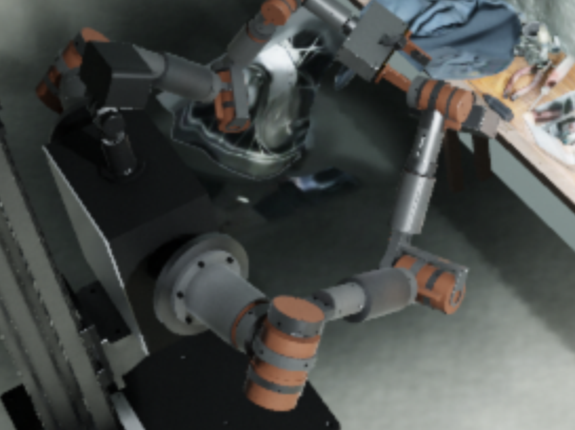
the translucent plastic tub located at [538, 129]–point [163, 201] distance (feet) = 2.7
the translucent plastic tub located at [538, 129] camera distance (feet) = 9.1
direct distance point [15, 266]–point [281, 310] (feet) = 1.6
point [163, 201] distance to camera (feet) = 7.7
closer: point [519, 47] or point [281, 310] = point [281, 310]
